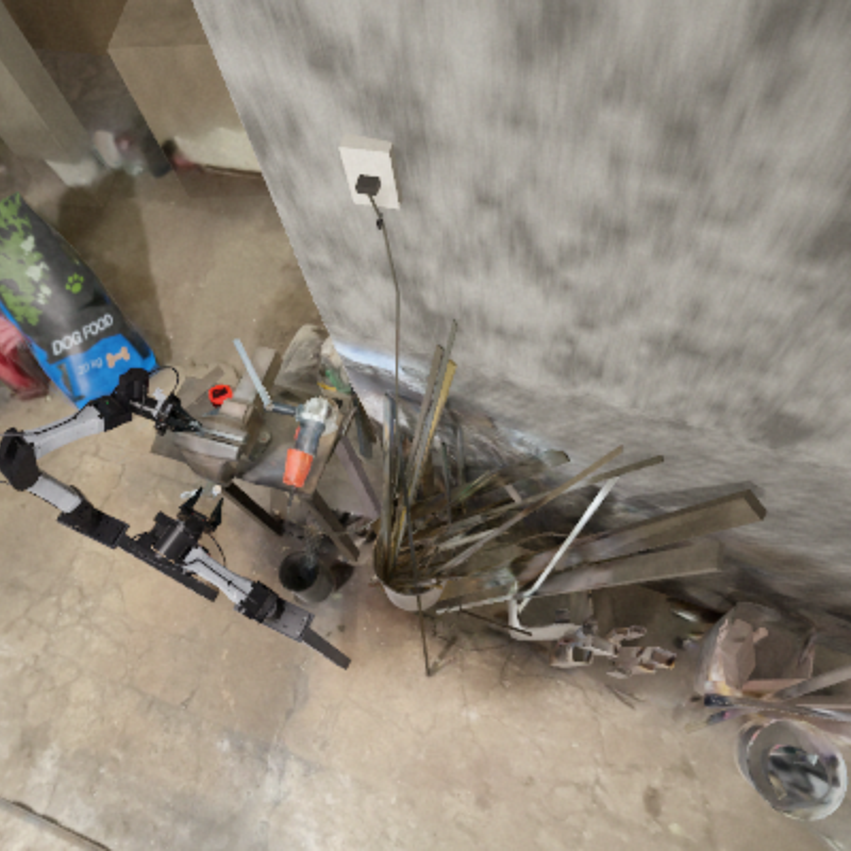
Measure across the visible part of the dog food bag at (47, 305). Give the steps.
True size: about 39.3 cm
Edges: (19, 330), (91, 267)
Apparent size = sqrt((91 - 19)^2 + (330 - 267)^2) = 96 px
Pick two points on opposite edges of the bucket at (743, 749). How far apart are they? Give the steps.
True size: about 30.2 cm
Edges: (759, 794), (826, 734)
Apparent size = sqrt((826 - 759)^2 + (794 - 734)^2) = 90 px
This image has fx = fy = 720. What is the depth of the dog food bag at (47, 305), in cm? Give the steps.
Distance from the camera = focal length * true size / apparent size = 720 * 39.3 / 96 = 294.7 cm
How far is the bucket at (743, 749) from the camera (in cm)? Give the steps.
Distance from the camera = focal length * true size / apparent size = 720 * 30.2 / 90 = 241.6 cm
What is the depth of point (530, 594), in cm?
226.4
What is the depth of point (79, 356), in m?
3.119
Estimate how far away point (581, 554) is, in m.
2.066
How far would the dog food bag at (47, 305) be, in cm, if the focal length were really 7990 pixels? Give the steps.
Distance from the camera = focal length * true size / apparent size = 7990 * 39.3 / 96 = 3270.9 cm
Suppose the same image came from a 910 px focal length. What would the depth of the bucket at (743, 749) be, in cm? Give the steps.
Distance from the camera = focal length * true size / apparent size = 910 * 30.2 / 90 = 305.4 cm
